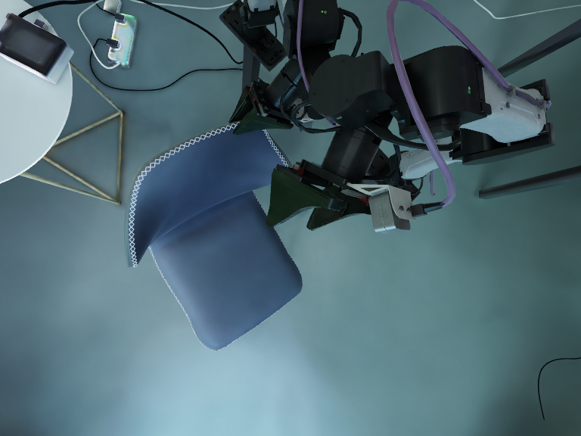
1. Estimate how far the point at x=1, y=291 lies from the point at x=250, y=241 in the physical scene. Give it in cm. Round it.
119
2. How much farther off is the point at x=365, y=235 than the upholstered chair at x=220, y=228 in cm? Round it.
59
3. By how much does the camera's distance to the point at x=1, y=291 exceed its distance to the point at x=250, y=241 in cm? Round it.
23
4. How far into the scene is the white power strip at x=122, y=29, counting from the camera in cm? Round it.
131
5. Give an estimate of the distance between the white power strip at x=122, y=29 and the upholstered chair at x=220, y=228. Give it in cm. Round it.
114
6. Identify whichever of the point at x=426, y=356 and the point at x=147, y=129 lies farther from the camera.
point at x=426, y=356
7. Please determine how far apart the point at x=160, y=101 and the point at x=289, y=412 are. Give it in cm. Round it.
161
